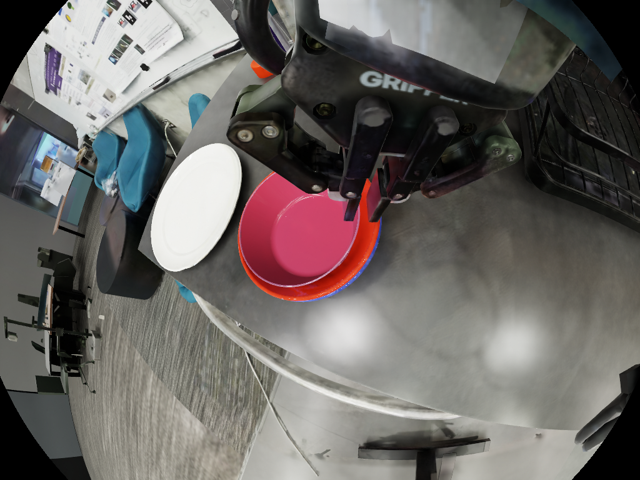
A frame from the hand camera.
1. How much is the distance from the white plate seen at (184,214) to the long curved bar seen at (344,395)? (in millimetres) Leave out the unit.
372
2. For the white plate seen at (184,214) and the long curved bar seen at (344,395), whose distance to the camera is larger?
white plate
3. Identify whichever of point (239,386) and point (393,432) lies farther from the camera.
point (239,386)
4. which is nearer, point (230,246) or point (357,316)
point (357,316)
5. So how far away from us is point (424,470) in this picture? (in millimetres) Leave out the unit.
542
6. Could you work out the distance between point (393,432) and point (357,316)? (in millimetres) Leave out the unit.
1035
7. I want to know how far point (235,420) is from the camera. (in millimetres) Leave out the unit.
1083
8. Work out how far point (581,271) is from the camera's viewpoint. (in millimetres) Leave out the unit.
138
